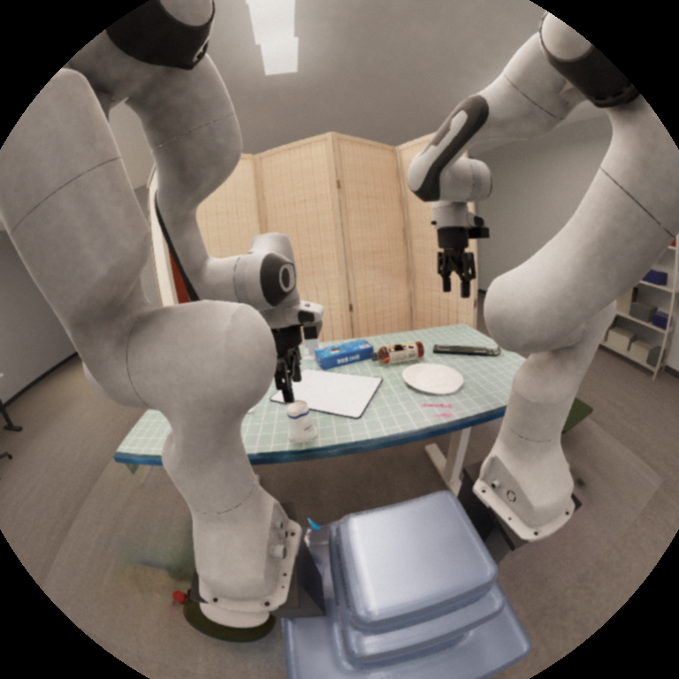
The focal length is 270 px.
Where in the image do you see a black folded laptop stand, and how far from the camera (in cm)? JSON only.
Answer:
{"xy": [442, 347], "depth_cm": 99.4}

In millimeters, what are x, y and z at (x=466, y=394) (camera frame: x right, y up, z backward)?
(366, -159, -703)

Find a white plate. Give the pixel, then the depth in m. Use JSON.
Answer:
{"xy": [416, 377], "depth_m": 0.828}

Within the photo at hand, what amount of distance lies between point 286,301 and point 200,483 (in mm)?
340

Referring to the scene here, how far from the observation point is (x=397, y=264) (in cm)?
148.0

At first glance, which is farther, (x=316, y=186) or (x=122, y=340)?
(x=316, y=186)

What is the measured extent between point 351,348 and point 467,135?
0.795m

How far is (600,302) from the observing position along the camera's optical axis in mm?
185

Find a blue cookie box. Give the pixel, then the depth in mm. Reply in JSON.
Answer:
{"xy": [327, 356], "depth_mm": 940}

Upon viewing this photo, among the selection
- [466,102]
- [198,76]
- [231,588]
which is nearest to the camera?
[198,76]

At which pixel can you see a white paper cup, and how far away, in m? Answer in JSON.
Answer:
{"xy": [298, 415], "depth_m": 0.590}

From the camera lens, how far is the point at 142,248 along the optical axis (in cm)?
15.7

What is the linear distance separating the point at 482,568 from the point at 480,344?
92.0 centimetres

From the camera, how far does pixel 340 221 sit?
3.919ft

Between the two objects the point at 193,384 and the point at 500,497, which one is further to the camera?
the point at 500,497

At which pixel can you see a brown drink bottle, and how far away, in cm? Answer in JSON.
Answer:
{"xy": [412, 350], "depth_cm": 92.1}

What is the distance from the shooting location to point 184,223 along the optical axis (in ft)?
0.991

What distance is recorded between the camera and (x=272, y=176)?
1.221 meters

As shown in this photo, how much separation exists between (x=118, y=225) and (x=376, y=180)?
1420 mm

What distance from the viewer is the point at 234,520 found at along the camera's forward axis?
0.271 meters

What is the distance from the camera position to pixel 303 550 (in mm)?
449

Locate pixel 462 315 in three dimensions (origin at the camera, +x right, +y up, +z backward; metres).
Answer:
(0.638, 0.126, -1.284)
